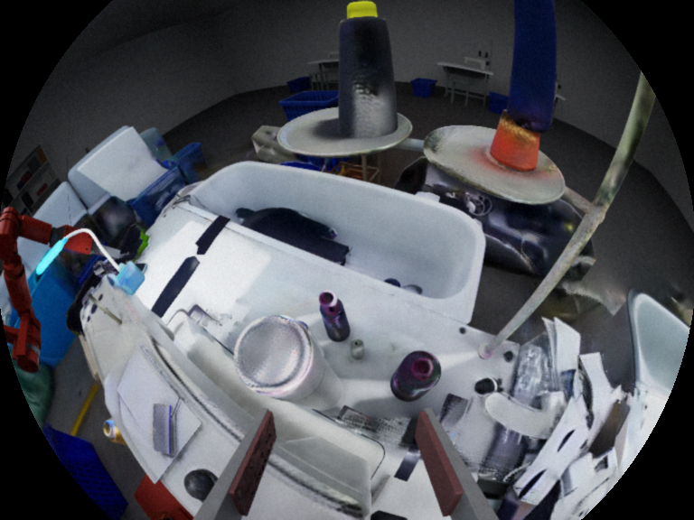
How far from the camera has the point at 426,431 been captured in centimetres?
8.6

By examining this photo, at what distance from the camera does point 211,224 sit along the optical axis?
57.0 centimetres

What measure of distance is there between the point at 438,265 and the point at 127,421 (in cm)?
72.3

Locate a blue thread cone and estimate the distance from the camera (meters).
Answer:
(518, 123), 0.107 meters

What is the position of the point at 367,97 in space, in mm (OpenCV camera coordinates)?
(14, -113, 141)

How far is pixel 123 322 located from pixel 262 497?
211 mm

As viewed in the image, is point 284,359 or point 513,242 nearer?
point 284,359

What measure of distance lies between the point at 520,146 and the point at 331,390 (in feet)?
0.90

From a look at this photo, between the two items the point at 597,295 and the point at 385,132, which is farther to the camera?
the point at 597,295

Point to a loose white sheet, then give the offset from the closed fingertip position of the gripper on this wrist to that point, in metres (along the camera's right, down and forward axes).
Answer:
[142, 404], offset (-0.156, 0.026, 0.012)

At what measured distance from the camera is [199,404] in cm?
12.4

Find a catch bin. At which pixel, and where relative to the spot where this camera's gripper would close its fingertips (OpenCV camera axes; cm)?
(450, 242), offset (27.8, -13.2, 50.5)

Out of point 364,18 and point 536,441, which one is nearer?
point 364,18

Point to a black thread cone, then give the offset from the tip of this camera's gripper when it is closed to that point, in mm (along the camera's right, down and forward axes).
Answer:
[365,83], offset (13, -205, 33)

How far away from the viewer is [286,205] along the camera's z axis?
2.833ft

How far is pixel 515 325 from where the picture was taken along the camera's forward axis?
0.760 ft

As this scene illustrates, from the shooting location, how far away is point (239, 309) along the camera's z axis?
16.04 inches

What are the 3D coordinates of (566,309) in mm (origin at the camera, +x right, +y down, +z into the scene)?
(1253, 282, 957)

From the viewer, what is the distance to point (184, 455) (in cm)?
9.8

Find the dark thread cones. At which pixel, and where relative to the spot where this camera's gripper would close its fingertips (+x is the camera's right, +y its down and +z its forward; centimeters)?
(426,366), offset (8.6, 3.0, 13.0)

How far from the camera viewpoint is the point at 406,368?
234 millimetres

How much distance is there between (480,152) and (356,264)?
0.61m
